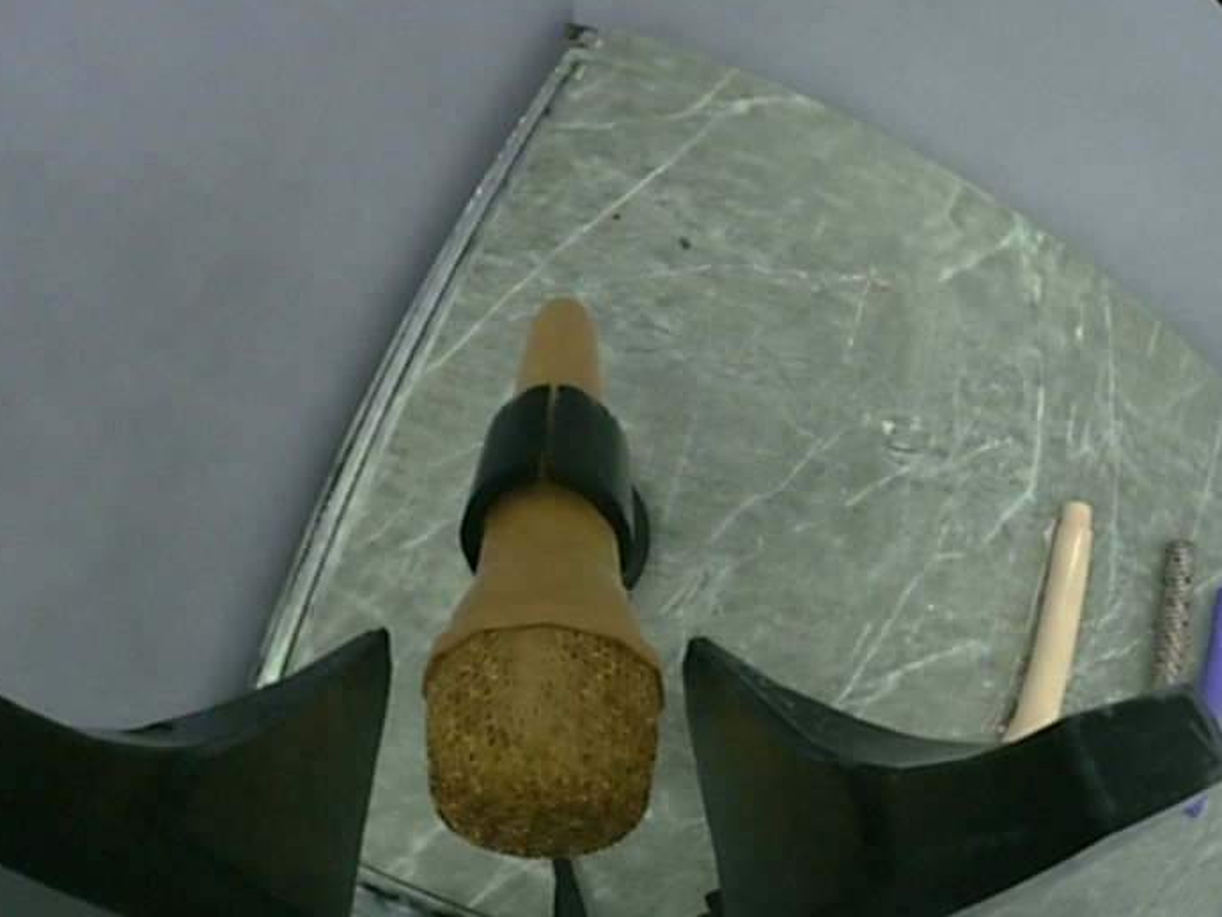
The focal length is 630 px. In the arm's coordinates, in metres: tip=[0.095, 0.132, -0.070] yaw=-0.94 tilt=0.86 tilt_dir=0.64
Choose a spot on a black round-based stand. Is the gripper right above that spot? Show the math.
Black round-based stand: at (587, 467)
Where the gripper would land: (538, 624)
Error right in the picture ≈ 0.013 m
Error up in the picture ≈ 0.039 m
Picture right, in the arm's axes = (cos(yaw), sin(yaw)) = (cos(-0.94), sin(-0.94)) = (0.590, -0.808)
Picture up, in the arm's axes = (-sin(yaw), cos(yaw)) = (0.808, 0.590)
Move = error right × picture right + error up × picture up = 0.013 × (0.590, -0.808) + 0.039 × (0.808, 0.590) = (0.039, 0.013) m
Target = tip + move = (0.095, 0.132) + (0.039, 0.013) = (0.134, 0.145) m
Distance to move = √(0.039² + 0.013²) = 0.041 m
Lined up (within 0.02 m)? 0.041 ≥ 0.02, so no
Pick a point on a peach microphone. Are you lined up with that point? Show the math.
Peach microphone: at (1057, 632)
Where the gripper would land: (538, 624)
Error right in the picture ≈ 0.378 m
Error up in the picture ≈ -0.044 m
Picture right, in the arm's axes = (cos(yaw), sin(yaw)) = (cos(-0.94), sin(-0.94)) = (0.590, -0.808)
Picture up, in the arm's axes = (-sin(yaw), cos(yaw)) = (0.808, 0.590)
Move = error right × picture right + error up × picture up = 0.378 × (0.590, -0.808) + (-0.044) × (0.808, 0.590) = (0.187, -0.331) m
Target = tip + move = (0.095, 0.132) + (0.187, -0.331) = (0.282, -0.199) m
Distance to move = √(0.187² + (-0.331)²) = 0.380 m
Lined up (within 0.02 m)? 0.380 ≥ 0.02, so no
